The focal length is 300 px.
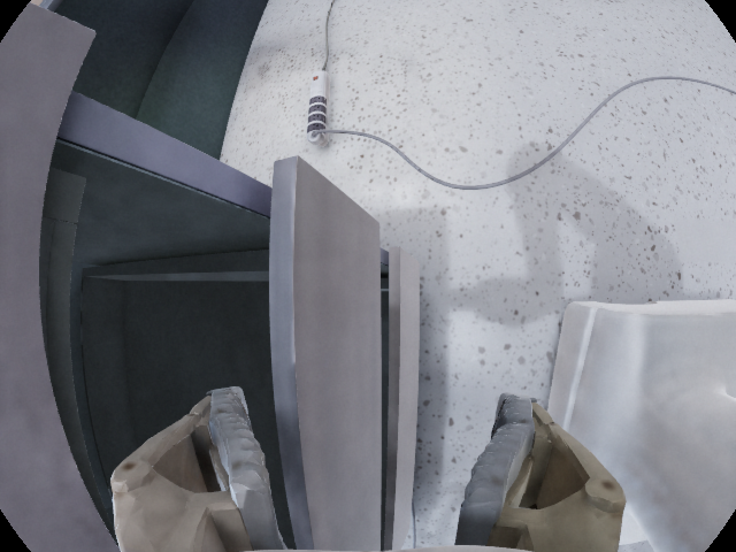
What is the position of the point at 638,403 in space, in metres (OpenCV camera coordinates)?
(0.313, 0.147, 0.224)

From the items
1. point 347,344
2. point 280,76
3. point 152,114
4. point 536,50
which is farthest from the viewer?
point 280,76

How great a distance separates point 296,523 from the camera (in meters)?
0.139

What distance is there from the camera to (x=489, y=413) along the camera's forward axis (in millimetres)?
541

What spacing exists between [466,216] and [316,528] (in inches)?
23.12

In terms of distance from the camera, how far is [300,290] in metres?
0.143

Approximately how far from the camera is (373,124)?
0.694 m

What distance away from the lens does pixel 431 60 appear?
25.70 inches

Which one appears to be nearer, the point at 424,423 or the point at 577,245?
the point at 577,245

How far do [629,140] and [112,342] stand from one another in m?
1.216

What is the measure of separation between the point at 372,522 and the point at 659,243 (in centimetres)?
73.4

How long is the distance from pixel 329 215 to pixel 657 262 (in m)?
0.693

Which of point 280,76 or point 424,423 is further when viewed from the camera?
point 280,76

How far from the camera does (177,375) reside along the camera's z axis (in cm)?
39.1

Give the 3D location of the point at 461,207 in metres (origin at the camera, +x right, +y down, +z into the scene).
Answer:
(0.198, -0.144, 0.602)

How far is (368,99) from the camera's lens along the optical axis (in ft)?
2.318

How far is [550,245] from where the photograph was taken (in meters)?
0.529
